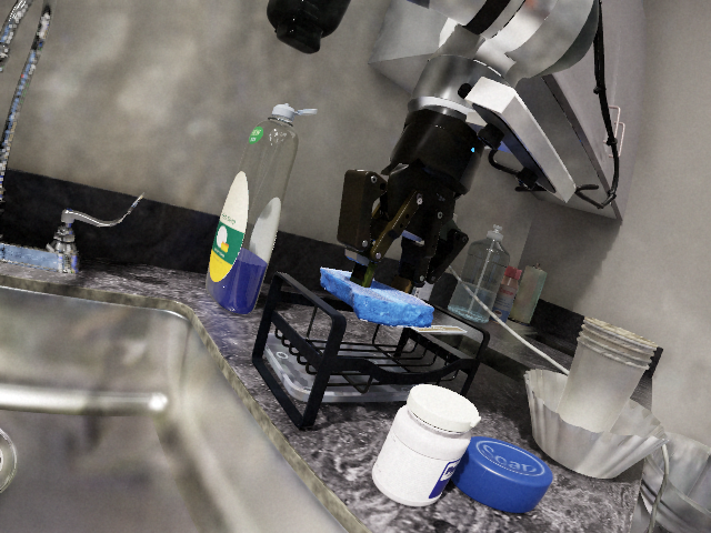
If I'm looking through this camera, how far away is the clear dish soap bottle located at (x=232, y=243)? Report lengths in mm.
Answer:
413 mm
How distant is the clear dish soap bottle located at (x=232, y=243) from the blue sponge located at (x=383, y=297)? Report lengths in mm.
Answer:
227 mm
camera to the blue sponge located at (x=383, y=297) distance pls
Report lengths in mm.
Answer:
265 mm
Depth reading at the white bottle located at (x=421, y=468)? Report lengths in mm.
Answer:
182 mm
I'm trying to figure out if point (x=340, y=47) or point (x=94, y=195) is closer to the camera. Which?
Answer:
Point (x=94, y=195)
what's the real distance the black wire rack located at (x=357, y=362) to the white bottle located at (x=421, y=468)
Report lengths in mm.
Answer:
87 mm
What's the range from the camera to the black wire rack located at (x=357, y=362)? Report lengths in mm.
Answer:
246 mm
